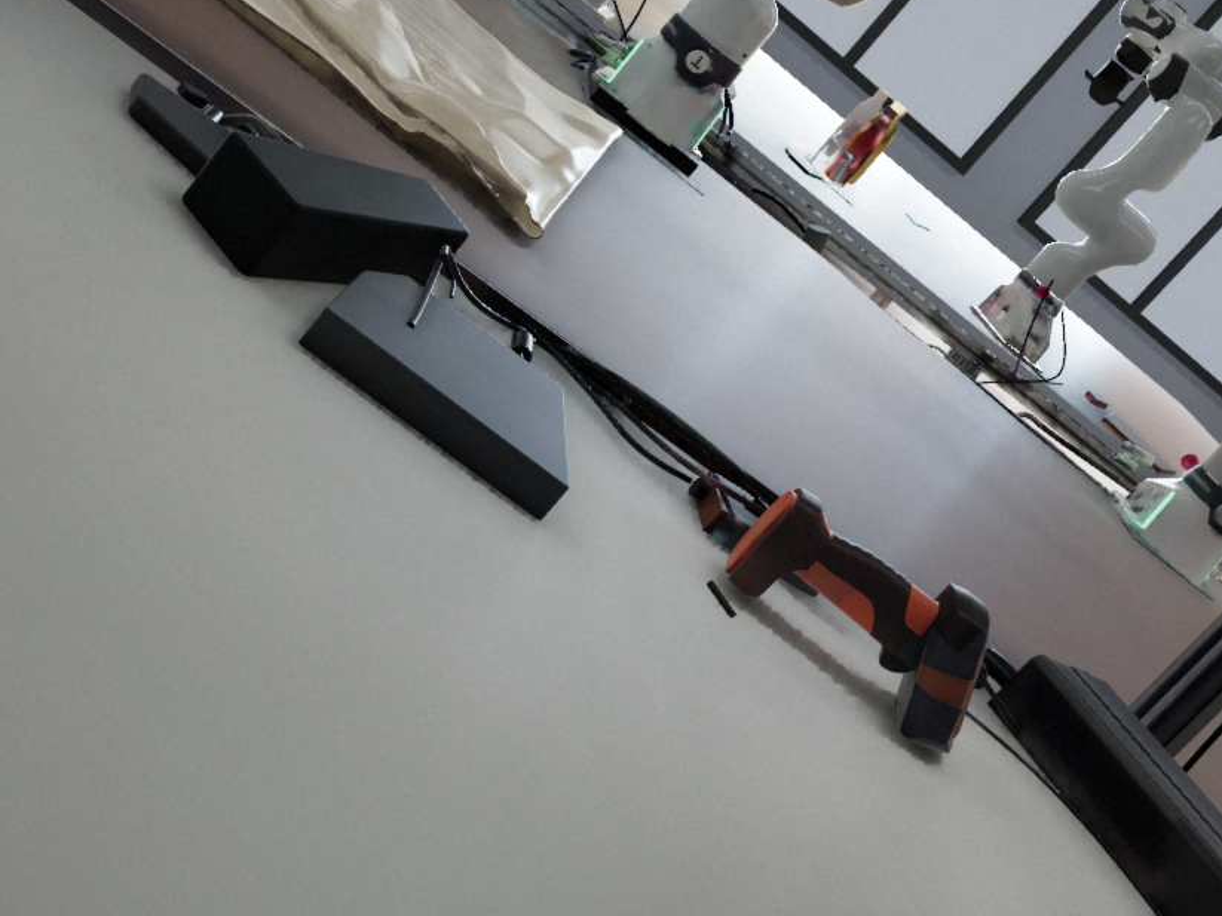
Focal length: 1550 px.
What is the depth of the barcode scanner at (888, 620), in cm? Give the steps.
Physical size ≈ 18.0 cm
Opposite edges: (764, 512), (972, 694)
Size in pixels = sqrt((972 - 764)^2 + (694 - 512)^2) = 276 px
Distance = focal length * physical size / size in pixels = 1550 * 18.0 / 276 = 101.1 cm
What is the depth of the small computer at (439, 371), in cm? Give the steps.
Physical size ≈ 16.4 cm
Opposite edges: (337, 296), (568, 466)
Size in pixels = sqrt((568 - 337)^2 + (466 - 296)^2) = 287 px
Distance = focal length * physical size / size in pixels = 1550 * 16.4 / 287 = 88.6 cm
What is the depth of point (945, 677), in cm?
100.7
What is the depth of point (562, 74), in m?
2.078
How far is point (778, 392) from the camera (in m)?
1.499
